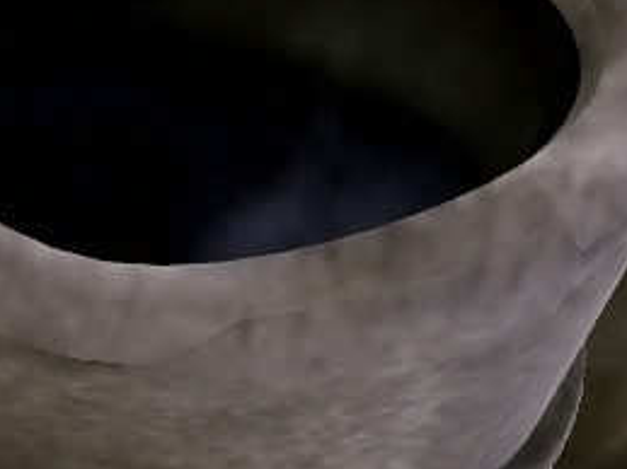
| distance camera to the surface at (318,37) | 0.273 metres |
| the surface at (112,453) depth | 0.230 metres |
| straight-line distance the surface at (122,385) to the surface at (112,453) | 0.026 metres |
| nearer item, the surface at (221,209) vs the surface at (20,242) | the surface at (20,242) |
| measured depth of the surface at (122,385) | 0.207 metres |
